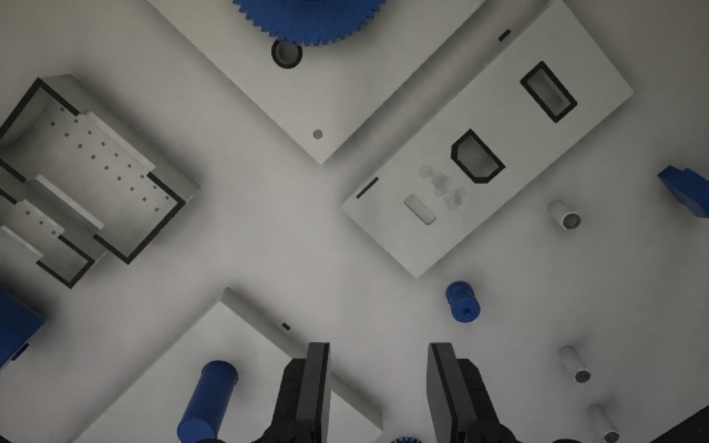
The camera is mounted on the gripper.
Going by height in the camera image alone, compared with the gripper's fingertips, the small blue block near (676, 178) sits higher.
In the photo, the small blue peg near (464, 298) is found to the right of the gripper.
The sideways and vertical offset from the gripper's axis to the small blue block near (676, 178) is 119 millimeters to the right and 50 millimeters up.
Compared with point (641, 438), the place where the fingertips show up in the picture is higher.
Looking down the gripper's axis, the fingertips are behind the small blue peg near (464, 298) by 56 millimeters.
